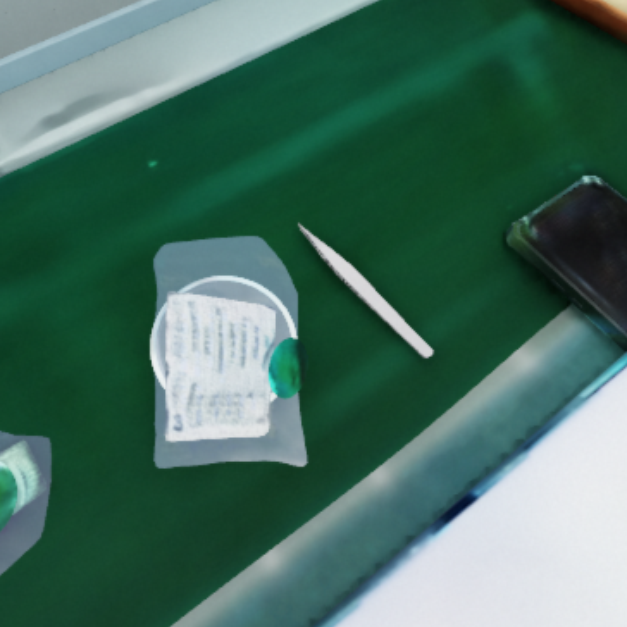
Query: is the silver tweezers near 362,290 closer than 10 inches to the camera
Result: No.
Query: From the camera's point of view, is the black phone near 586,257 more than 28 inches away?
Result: No.
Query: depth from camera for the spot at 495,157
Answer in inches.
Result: The camera is 16 inches from the spot at 495,157.
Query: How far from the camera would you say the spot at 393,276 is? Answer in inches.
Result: Depth: 14 inches.
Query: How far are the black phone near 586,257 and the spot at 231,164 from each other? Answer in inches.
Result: 9 inches or so.
